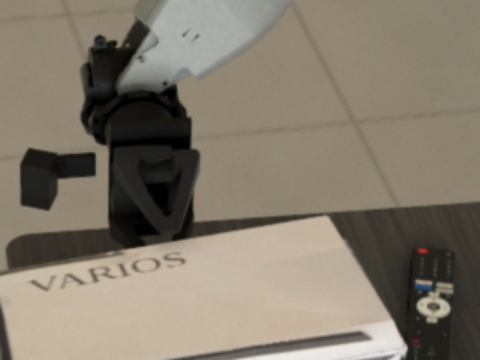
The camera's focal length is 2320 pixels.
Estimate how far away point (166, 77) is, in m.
1.92
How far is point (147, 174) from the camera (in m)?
1.81
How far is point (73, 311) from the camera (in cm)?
171.7
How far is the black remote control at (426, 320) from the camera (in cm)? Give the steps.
Physical size ≈ 3.8 cm
Opposite edges: (406, 319), (452, 322)
Apparent size = √((452 − 406)² + (322 − 319)²) = 46 px
Depth = focal length × physical size / apparent size = 2320 × 3.8 / 46 = 191.7 cm
